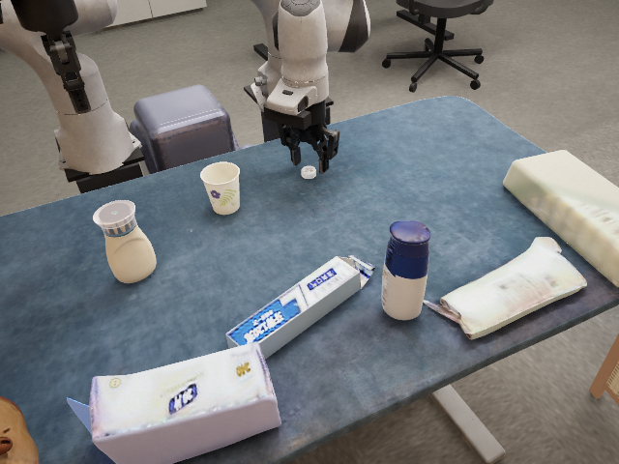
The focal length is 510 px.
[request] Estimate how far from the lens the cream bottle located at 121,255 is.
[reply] 84 cm
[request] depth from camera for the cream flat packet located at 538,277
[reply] 84 cm
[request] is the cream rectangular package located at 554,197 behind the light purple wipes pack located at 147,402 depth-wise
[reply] yes
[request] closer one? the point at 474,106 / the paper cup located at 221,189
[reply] the paper cup located at 221,189
